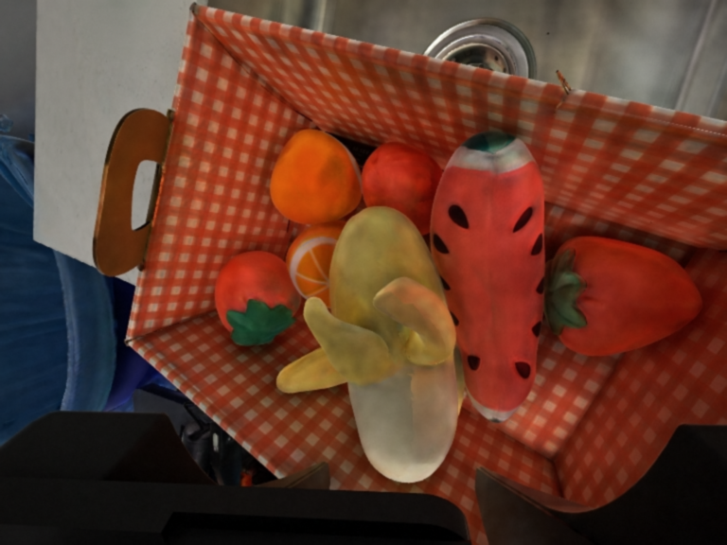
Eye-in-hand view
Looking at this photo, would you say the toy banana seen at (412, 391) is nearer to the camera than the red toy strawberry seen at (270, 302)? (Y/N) Y
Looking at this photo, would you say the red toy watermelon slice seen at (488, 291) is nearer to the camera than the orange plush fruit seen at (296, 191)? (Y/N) Y
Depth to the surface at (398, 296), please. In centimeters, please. 11.9 cm
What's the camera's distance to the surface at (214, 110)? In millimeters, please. 178 mm
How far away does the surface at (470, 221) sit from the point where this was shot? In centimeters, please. 14.0 cm
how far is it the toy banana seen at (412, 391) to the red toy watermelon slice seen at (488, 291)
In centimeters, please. 5.5 cm
